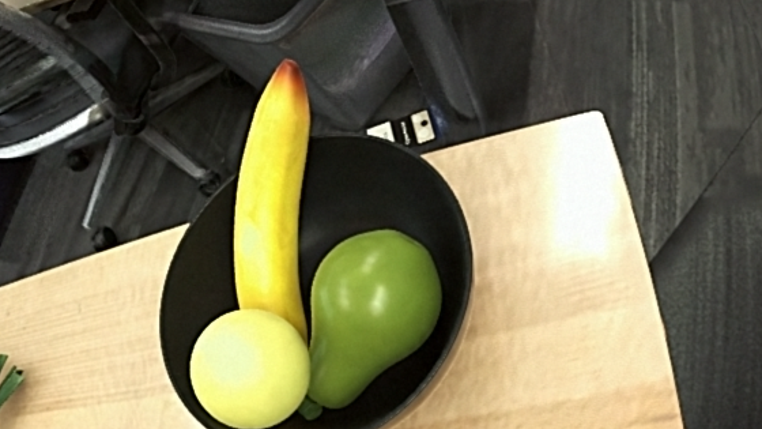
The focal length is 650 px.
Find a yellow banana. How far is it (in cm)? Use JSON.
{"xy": [266, 249], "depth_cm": 33.8}
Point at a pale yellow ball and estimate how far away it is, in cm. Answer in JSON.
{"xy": [246, 386], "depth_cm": 29.0}
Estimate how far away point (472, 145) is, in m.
0.38
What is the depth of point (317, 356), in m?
0.32
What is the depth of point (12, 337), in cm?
49.4
